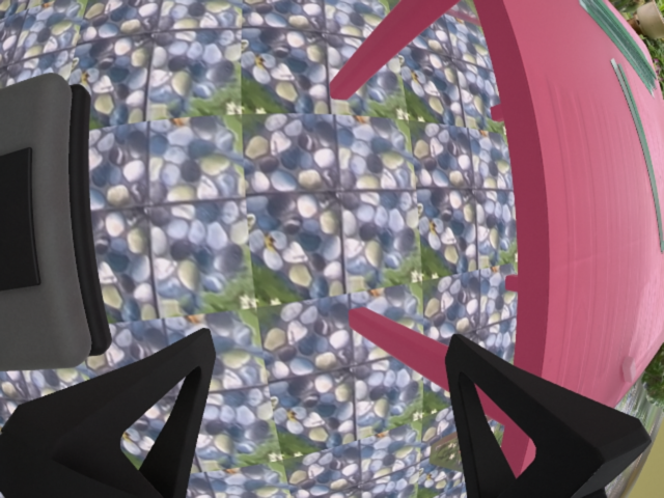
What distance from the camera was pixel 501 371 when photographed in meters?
0.074

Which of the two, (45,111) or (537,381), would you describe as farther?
(45,111)

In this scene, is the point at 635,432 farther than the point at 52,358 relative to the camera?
No

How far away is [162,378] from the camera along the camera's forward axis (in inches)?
2.92

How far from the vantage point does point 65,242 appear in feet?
1.180

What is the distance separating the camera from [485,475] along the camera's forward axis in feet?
0.248

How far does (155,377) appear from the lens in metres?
0.071

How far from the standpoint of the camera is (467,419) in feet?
0.295

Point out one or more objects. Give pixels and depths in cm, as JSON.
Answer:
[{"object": "heaped green strip", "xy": [615, 43], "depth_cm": 26.2}]

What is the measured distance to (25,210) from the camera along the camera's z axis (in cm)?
30.1

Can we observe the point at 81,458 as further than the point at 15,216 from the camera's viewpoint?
No

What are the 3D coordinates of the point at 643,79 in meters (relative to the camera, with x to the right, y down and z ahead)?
(0.535, -0.291, 0.308)

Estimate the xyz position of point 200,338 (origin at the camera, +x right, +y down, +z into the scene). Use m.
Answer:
(-0.045, 0.031, 0.101)

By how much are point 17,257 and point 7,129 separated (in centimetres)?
19.8

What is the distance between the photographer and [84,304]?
41.4 centimetres

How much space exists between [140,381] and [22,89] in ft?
1.821

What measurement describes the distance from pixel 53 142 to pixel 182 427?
0.484 m
